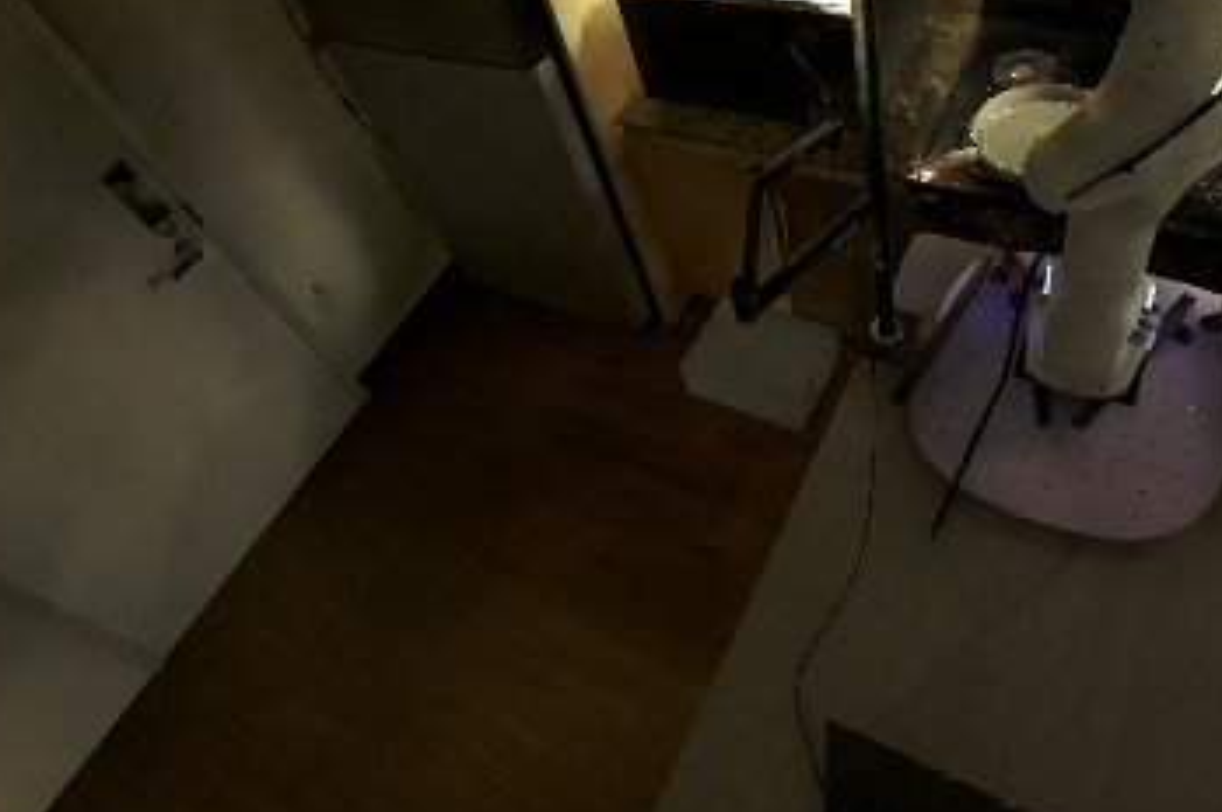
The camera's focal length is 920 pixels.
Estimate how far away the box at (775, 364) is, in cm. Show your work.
Physical span ~ 40.8 cm
Edges: (697, 337), (826, 383)
Span in the image = sqrt((826 - 697)**2 + (383 - 337)**2) = 137 px
Depth = focal length * physical span / span in the image = 920 * 40.8 / 137 = 274.0 cm
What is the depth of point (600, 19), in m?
2.26
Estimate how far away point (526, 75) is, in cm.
217.0
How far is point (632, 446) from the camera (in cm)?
277.2
